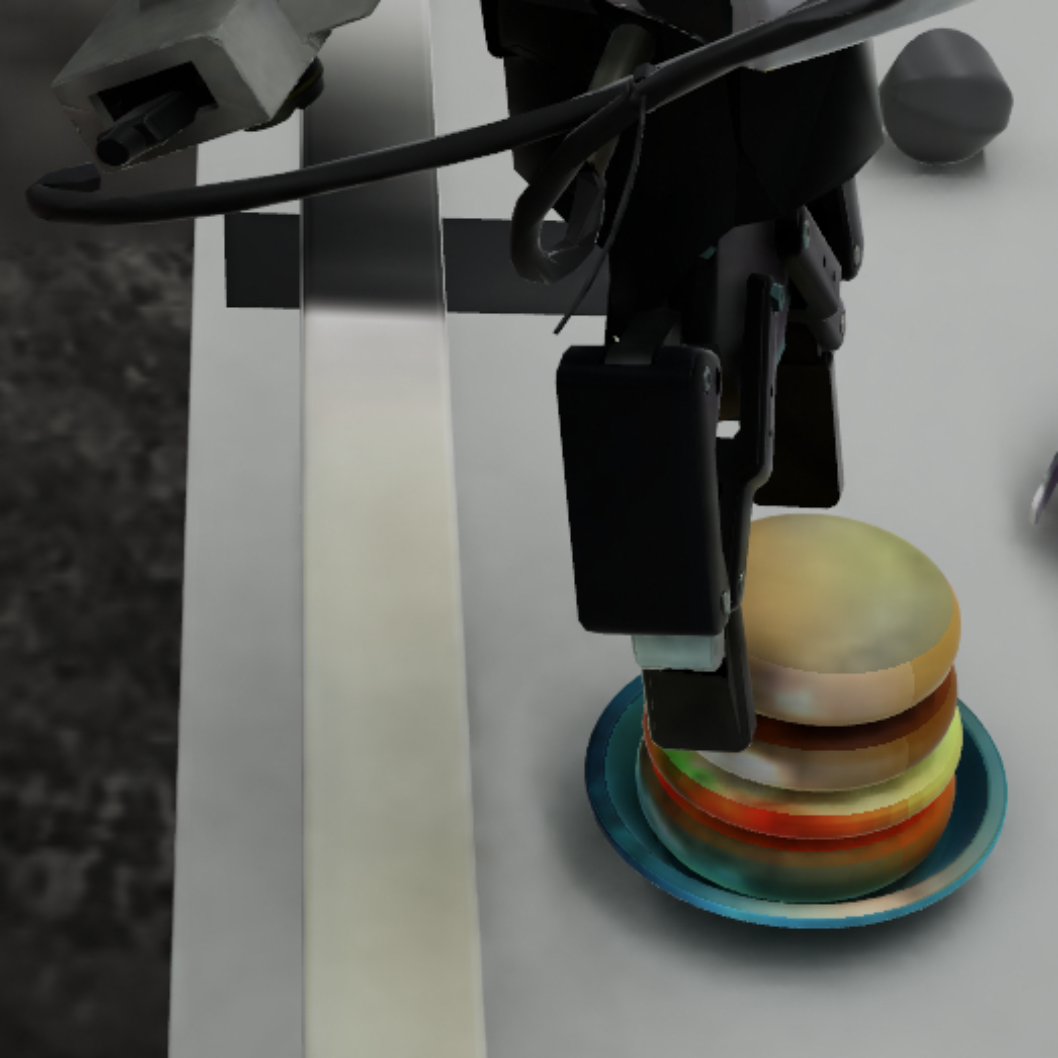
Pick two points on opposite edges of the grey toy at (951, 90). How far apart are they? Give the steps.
True span ~ 3.7 cm
Edge pixels: (896, 146), (988, 53)
Apparent span = sqrt((988 - 896)**2 + (146 - 53)**2) = 131 px
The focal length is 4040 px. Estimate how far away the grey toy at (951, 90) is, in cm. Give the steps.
Distance from the camera = focal length * true span / apparent span = 4040 * 3.7 / 131 = 114.1 cm
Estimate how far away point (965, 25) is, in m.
1.218
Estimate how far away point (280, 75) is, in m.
0.750
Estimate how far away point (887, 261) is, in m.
1.104
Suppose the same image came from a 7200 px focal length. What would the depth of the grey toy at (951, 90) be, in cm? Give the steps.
Distance from the camera = focal length * true span / apparent span = 7200 * 3.7 / 131 = 203.4 cm
